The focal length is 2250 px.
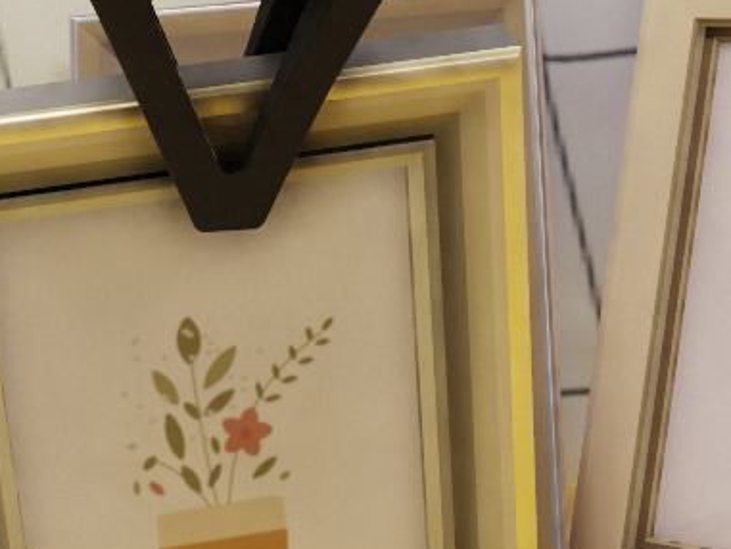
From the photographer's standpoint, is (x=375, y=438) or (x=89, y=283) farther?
(x=375, y=438)

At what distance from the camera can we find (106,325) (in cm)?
49.0

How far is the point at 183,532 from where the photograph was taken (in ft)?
1.694

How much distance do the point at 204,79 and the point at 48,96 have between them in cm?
3.3

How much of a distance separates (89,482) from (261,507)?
0.041 m

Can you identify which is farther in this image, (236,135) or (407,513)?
(407,513)

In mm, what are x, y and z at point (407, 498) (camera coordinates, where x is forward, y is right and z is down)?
(525, 10, 52)

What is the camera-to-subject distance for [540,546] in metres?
0.633

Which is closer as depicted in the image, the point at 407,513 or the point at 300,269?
the point at 300,269

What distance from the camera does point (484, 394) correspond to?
0.512 m

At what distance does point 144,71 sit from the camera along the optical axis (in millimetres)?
445

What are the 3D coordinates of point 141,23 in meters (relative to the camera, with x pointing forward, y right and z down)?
(0.435, -0.044, -0.049)

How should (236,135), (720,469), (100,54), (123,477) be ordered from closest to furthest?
(236,135)
(123,477)
(720,469)
(100,54)

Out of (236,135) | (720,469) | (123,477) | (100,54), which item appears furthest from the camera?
(100,54)

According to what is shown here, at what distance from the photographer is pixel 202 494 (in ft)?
1.684

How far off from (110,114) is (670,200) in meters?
0.230

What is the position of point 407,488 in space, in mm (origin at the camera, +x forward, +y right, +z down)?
(524, 10, 50)

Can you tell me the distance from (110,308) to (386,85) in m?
0.078

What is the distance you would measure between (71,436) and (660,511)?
0.207 meters

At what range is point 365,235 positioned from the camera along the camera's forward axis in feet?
1.621

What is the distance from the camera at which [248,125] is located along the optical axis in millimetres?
471

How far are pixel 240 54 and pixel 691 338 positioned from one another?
160 mm

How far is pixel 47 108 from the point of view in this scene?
46.2 centimetres
